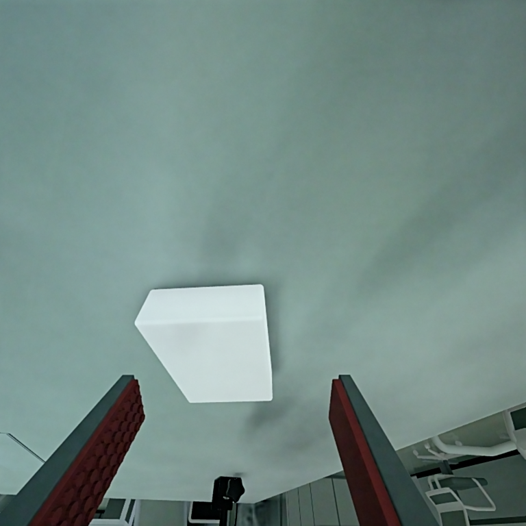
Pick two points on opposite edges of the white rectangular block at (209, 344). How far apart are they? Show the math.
Actual size ~ 6.6 cm
Edge pixels: (151, 347), (268, 342)
Size in pixels = sqrt((268 - 151)**2 + (347 - 342)**2) = 117 px
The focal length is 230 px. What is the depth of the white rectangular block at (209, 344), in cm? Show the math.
Distance from the camera = focal length * actual size / size in pixels = 230 * 6.6 / 117 = 13.0 cm
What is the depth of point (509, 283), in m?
0.134
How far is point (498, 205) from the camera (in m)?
0.103
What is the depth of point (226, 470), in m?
0.476
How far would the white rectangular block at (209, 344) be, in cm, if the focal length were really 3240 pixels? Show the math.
Distance from the camera = focal length * actual size / size in pixels = 3240 * 6.6 / 117 = 182.8 cm
